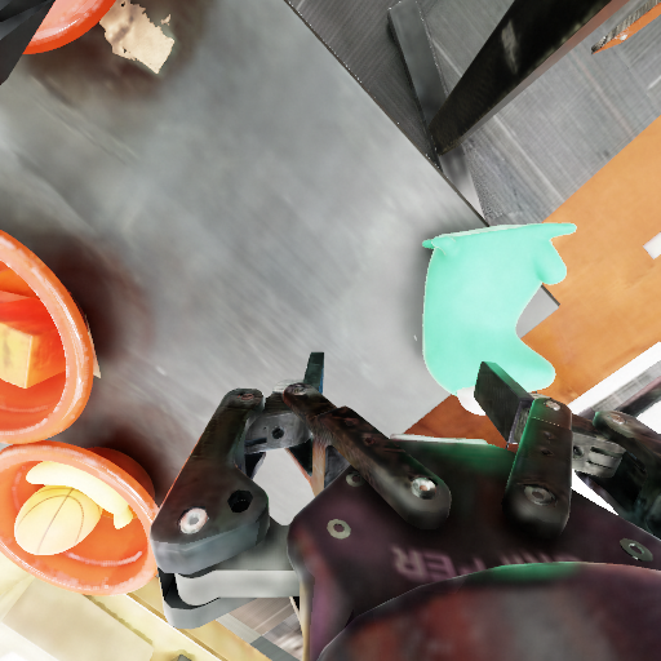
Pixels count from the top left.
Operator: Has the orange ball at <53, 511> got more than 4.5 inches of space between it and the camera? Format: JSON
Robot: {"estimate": true}
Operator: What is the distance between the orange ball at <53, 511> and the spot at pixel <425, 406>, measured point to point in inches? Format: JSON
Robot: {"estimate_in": 13.3}
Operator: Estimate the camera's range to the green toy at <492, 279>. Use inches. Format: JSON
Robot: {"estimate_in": 6.8}
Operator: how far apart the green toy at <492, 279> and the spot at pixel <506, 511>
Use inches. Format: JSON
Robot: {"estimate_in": 5.3}
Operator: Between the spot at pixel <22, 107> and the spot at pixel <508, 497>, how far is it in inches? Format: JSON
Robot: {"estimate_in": 14.0}
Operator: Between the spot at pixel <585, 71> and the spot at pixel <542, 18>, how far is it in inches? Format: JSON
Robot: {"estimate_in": 26.4}
